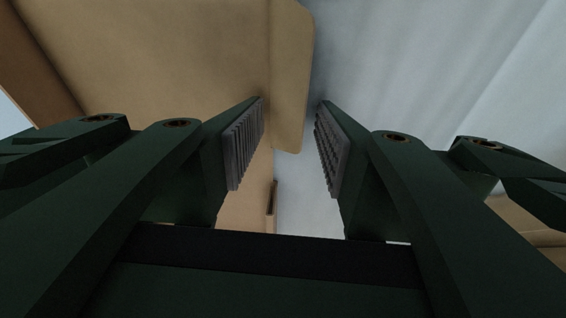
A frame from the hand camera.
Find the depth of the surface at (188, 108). 5.1 inches
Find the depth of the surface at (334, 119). 3.0 inches
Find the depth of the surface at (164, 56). 4.3 inches
